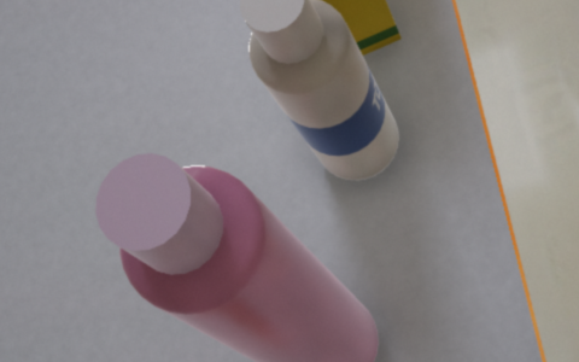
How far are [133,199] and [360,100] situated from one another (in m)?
0.118

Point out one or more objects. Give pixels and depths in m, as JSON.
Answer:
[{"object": "pink bottle", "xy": [329, 328], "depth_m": 0.301}, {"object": "white container", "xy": [345, 109], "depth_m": 0.322}]

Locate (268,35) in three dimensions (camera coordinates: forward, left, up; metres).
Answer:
(0.285, 0.005, 0.035)

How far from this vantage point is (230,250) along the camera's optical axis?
0.236 metres

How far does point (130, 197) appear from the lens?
22.1cm

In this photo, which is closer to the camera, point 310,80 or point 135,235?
point 135,235

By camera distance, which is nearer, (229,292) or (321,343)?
(229,292)

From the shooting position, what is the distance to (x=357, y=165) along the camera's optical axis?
14.21 inches

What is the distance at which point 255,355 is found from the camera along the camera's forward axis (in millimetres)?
289

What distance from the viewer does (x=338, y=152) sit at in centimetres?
34.9

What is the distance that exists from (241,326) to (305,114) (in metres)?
0.080

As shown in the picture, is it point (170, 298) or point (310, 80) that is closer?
point (170, 298)

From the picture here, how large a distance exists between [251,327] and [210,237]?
0.038m

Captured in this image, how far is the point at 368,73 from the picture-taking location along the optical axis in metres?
0.330

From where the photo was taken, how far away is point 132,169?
0.223m

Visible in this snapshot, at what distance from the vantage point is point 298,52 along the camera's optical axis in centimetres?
29.5

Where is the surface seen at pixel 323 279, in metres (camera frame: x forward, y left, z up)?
(0.292, -0.008, -0.024)

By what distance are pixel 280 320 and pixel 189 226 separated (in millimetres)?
56
